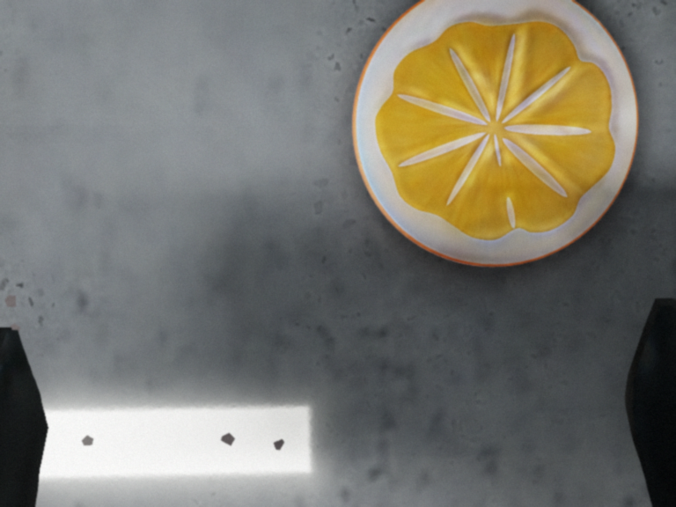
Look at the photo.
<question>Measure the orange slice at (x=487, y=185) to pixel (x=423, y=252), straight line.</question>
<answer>I'd say 0.018 m.</answer>
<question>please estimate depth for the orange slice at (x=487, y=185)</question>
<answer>Roughly 0.149 m.</answer>
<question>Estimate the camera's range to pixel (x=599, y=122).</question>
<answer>Roughly 0.149 m from the viewpoint.</answer>
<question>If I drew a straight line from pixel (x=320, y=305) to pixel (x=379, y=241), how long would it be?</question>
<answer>Around 0.018 m.</answer>
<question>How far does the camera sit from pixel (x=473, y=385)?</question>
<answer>Looks like 0.156 m.</answer>
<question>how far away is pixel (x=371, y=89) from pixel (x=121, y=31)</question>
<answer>Just about 0.050 m.</answer>
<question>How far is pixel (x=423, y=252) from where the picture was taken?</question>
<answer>Roughly 0.154 m.</answer>
